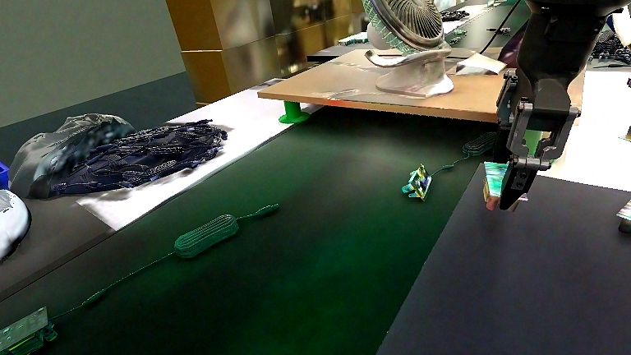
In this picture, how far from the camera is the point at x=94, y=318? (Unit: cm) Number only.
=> 35.6
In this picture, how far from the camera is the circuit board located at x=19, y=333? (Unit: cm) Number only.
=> 32.3
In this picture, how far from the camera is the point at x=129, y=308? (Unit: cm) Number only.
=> 36.2
